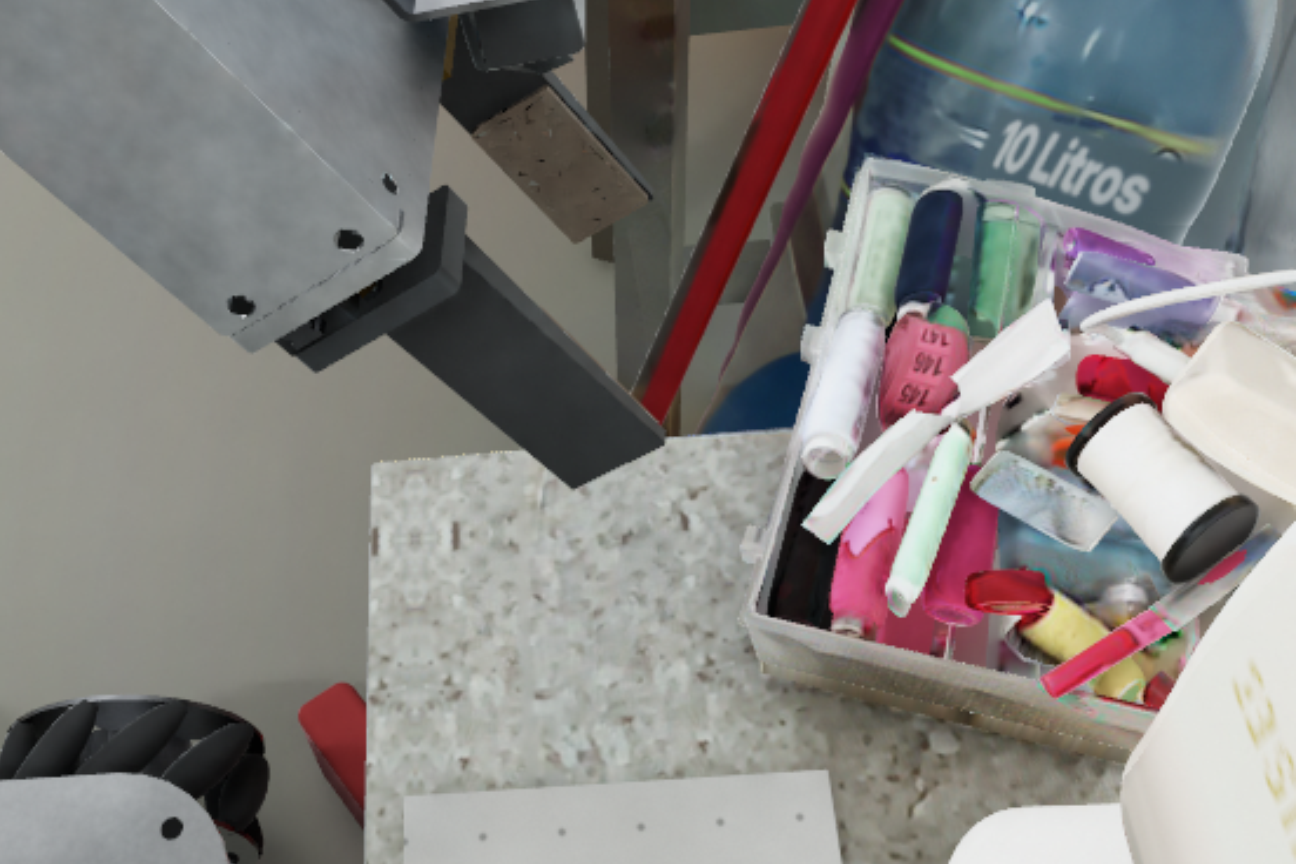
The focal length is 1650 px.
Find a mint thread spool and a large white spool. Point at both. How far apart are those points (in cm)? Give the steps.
Mint thread spool: at (900, 597), depth ≈ 44.6 cm
Large white spool: at (1149, 454), depth ≈ 43.9 cm
Gap in the image plane ≈ 7.6 cm
Depth gap = 44.6 - 43.9 = 0.7 cm
Total distance = sqrt(gap in the image plane^2 + depth gap^2) = sqrt(7.6^2 + 0.7^2) = 7.6 cm
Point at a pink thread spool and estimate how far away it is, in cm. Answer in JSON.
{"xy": [860, 569], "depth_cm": 45.1}
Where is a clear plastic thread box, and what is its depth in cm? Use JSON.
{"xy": [799, 651], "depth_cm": 45.8}
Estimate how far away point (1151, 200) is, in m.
0.727
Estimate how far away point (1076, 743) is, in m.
0.460
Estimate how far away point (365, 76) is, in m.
0.311
